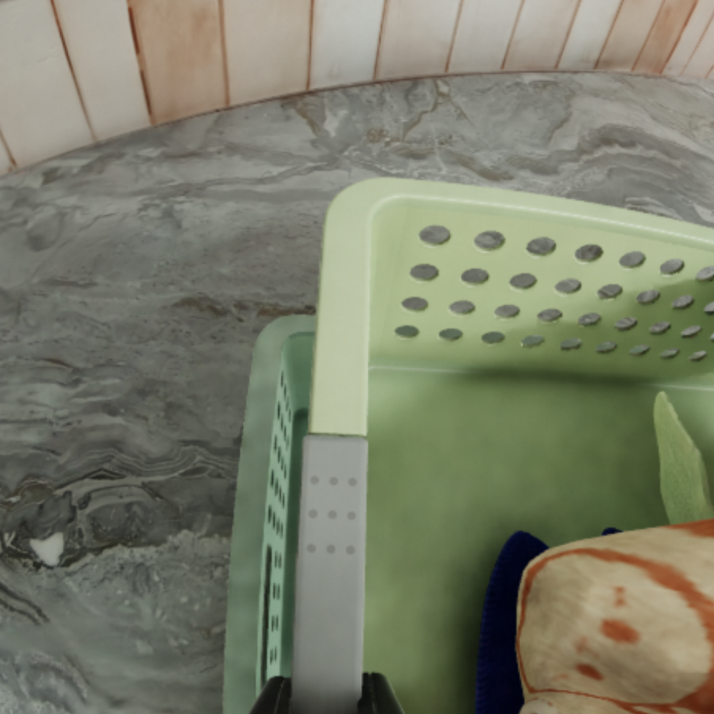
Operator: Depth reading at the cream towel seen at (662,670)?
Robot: approx. 75 millimetres
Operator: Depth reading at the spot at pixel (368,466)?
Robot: approx. 177 millimetres
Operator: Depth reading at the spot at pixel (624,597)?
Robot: approx. 88 millimetres
